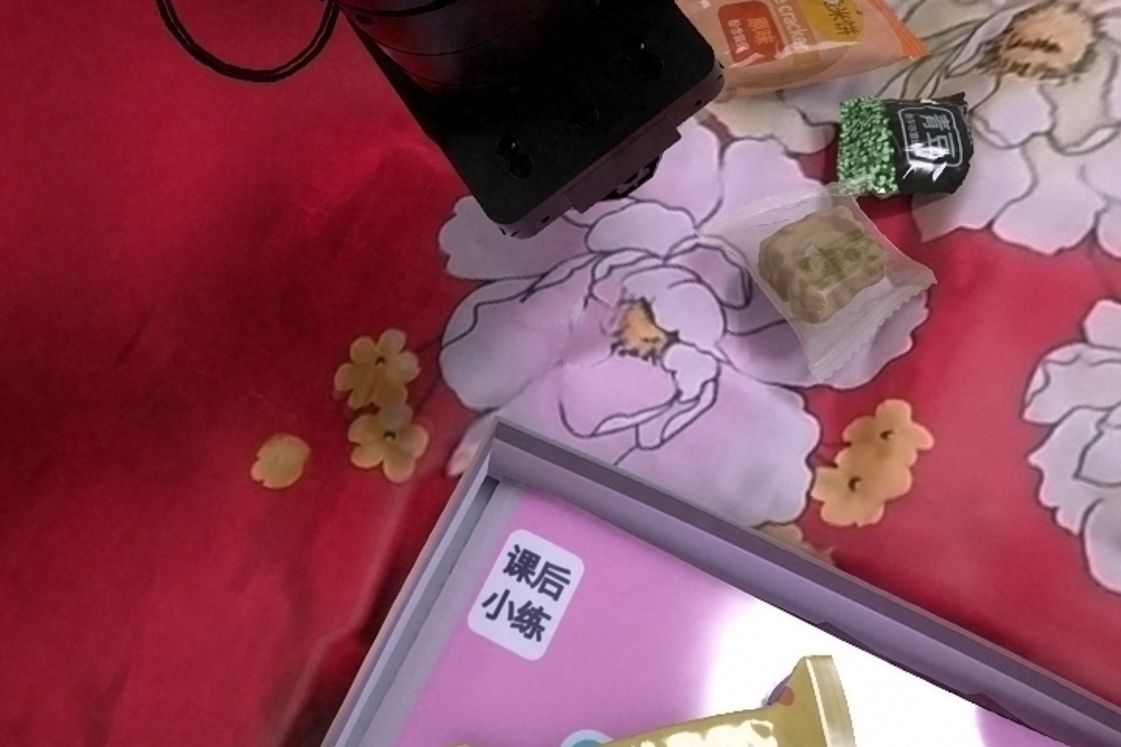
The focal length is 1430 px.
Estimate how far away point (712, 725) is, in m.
0.39
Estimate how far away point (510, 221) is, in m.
0.33
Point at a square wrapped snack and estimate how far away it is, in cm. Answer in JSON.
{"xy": [827, 302], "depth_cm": 45.9}
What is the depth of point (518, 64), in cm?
32.3
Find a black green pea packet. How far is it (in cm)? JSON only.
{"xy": [911, 139], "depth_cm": 50.0}
